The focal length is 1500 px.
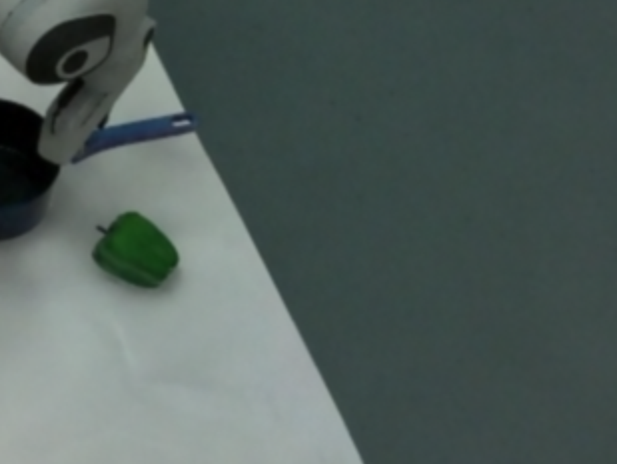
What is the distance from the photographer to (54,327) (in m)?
1.774

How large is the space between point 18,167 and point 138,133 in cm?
17.3

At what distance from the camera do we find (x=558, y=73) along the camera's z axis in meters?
3.248

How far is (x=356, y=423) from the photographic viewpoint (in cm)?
265.3

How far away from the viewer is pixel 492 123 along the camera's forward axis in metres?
3.127

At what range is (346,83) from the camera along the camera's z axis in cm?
311.2

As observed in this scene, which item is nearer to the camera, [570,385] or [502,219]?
[570,385]

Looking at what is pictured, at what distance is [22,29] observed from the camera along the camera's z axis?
1.510m

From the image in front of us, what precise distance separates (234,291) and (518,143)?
1381 millimetres

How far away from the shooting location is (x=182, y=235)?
1.888 m

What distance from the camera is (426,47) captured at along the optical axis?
321.6 cm

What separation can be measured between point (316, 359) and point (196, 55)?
73.6 cm

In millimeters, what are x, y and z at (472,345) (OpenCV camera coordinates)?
(300, 207, 2798)

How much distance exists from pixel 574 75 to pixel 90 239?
1666 millimetres

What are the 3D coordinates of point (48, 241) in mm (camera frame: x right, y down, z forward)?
(-321, 12, 1842)

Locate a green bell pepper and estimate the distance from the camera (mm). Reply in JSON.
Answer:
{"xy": [124, 249], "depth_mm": 1781}
